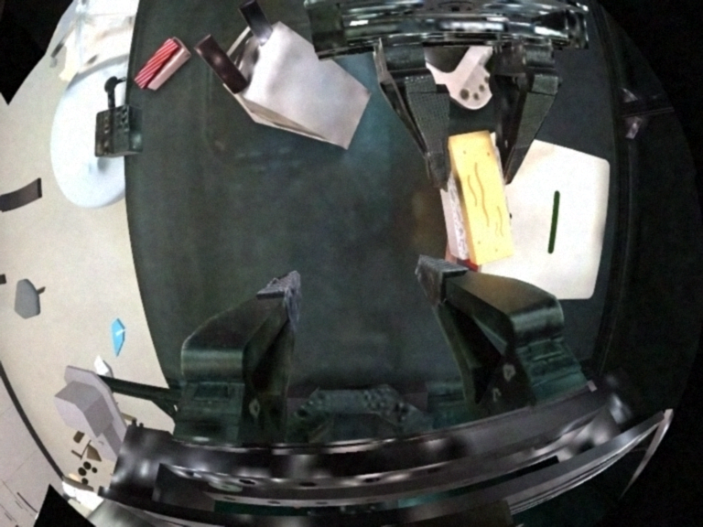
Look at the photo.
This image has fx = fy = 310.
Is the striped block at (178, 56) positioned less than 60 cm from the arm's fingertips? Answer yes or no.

yes

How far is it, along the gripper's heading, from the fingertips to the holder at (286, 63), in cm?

16

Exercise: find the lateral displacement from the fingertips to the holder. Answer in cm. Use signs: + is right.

-5

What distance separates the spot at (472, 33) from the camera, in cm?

11

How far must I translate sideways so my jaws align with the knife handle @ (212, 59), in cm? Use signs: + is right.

-10

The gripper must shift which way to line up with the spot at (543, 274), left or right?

right

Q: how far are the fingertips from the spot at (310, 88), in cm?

20

